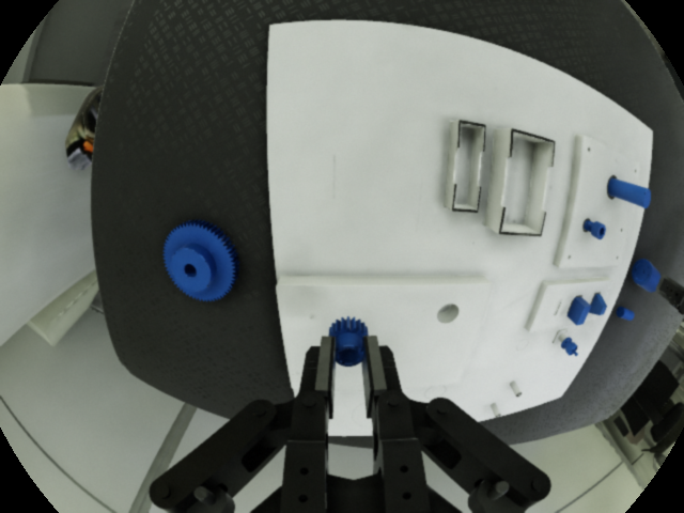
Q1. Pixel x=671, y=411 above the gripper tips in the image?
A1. no

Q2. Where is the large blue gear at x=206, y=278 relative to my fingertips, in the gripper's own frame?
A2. 3.8 inches left / 0.8 inches up / 1.9 inches forward

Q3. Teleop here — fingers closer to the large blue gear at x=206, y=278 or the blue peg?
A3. large blue gear

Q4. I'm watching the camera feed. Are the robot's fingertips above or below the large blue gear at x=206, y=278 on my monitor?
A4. below

